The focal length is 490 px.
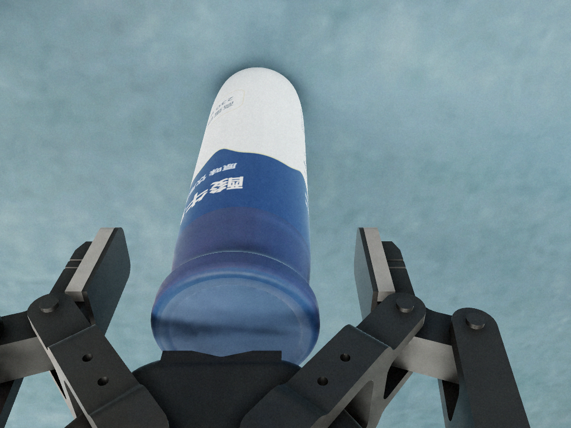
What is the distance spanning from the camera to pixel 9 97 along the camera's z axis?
0.282 meters

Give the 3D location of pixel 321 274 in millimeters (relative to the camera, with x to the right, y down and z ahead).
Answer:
(26, 44, 358)

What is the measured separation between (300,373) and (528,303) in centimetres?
31.9

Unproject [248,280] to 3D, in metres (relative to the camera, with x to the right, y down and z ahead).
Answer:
(-0.010, 0.017, 0.130)

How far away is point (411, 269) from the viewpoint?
35.6 centimetres

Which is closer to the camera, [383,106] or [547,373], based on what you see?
[383,106]

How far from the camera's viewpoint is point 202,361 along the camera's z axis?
0.412ft

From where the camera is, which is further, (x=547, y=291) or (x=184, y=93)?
(x=547, y=291)

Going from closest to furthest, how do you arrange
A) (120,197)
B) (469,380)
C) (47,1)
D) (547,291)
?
(469,380)
(47,1)
(120,197)
(547,291)

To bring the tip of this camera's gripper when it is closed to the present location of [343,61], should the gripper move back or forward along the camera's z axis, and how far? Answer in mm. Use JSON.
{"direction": "forward", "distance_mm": 83}

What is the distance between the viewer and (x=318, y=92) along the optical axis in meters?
0.282

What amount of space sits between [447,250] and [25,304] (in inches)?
12.31

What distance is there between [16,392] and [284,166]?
0.112 m

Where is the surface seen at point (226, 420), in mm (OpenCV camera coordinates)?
(-13, 46, 111)

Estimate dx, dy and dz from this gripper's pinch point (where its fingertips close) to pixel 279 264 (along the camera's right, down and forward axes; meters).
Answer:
(0.015, 0.005, -0.055)

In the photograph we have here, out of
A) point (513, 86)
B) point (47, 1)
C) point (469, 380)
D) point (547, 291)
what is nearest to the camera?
point (469, 380)

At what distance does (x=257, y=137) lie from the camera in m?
0.195

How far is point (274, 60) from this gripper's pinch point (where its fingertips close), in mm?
125

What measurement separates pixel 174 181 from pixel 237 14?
0.361 feet

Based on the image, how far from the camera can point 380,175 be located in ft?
1.025

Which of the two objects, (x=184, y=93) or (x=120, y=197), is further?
(x=120, y=197)

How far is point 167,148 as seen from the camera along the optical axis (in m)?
0.301

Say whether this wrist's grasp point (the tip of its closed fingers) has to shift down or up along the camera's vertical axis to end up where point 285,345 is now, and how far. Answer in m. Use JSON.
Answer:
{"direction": "down", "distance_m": 0.029}

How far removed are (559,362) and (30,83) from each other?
1.449 feet

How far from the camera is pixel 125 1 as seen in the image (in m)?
0.254

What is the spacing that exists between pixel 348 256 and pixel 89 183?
179mm

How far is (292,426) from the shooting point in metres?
0.100
